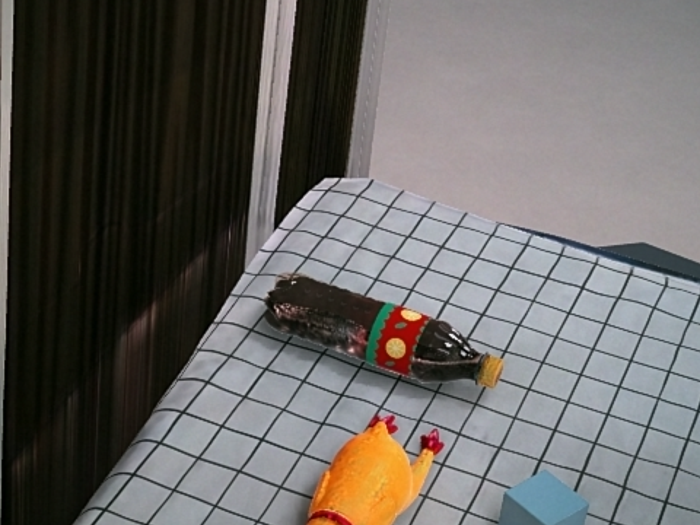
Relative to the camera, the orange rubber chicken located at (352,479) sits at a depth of 1.29 m.
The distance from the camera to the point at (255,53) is 1.88 m.
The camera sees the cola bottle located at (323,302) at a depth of 1.50 m.
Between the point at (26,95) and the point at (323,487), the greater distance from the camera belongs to the point at (26,95).
